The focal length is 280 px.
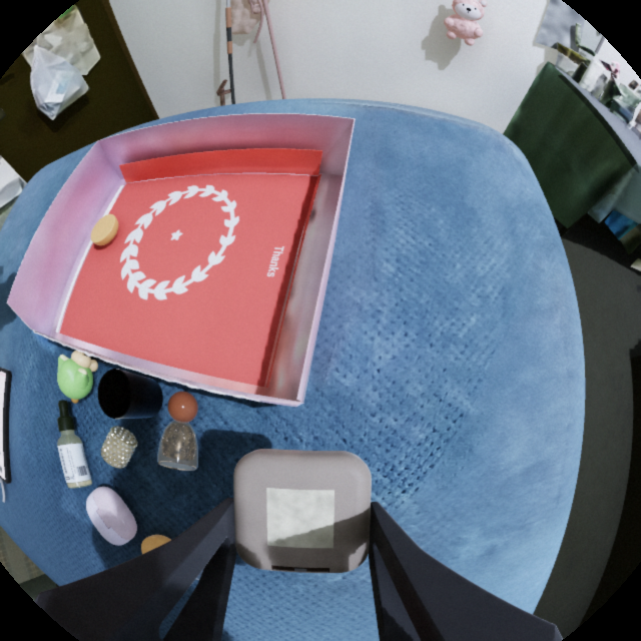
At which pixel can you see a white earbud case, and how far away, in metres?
(113,509), 0.143 metres

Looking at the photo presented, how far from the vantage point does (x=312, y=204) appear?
239 mm

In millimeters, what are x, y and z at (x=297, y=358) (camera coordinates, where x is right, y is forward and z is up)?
(-16, 200, -27)

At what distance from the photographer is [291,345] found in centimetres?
20.3

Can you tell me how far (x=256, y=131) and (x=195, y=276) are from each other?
149 millimetres

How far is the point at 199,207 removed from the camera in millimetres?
246

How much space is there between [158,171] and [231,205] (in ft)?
0.41

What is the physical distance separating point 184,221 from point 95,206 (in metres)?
0.16

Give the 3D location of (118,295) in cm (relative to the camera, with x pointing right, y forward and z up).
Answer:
(-19.7, 21.9, 2.4)

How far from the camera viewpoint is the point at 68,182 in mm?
196

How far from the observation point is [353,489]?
7.8cm

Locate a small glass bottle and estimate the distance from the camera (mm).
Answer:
[73,447], 158 mm

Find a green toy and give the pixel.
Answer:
(81, 366)

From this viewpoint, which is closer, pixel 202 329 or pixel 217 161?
pixel 202 329

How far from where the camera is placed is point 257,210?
24.2 centimetres

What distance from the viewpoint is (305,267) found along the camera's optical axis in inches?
8.73

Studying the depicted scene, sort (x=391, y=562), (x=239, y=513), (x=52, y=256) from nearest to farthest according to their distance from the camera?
(x=391, y=562) → (x=239, y=513) → (x=52, y=256)

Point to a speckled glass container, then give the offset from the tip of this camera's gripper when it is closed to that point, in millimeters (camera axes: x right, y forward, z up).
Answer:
(177, 454), offset (-90, 72, -21)

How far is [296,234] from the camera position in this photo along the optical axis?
0.23 meters

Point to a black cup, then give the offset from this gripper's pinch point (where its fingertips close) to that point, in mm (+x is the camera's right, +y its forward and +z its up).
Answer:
(146, 393), offset (-121, 87, 17)

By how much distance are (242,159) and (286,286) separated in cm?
15.0

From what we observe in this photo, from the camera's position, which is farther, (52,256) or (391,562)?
(52,256)

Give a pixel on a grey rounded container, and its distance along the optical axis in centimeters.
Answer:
(296, 526), 7.3 centimeters
